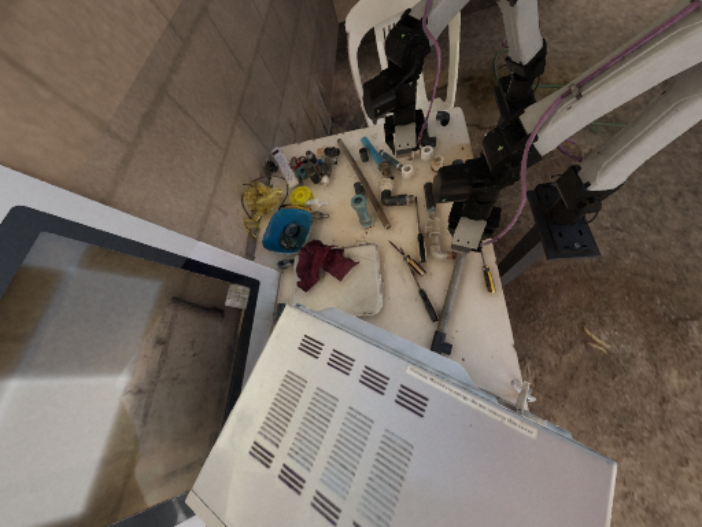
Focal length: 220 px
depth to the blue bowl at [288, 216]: 808 mm
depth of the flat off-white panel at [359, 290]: 633 mm
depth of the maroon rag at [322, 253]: 641 mm
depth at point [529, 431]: 271 mm
